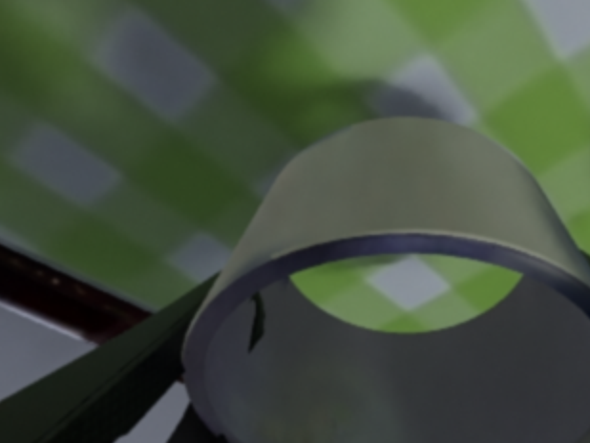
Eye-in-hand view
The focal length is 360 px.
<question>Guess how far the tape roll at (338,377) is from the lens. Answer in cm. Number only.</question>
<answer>11.7</answer>
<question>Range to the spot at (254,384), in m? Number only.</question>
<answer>0.100</answer>
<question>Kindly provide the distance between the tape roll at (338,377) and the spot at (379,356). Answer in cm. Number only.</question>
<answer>1.5</answer>
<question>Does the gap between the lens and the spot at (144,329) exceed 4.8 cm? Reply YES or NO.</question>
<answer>YES</answer>
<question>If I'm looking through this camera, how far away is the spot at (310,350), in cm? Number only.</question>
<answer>11.8</answer>
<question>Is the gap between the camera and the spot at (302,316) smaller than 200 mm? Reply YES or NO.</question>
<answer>YES</answer>
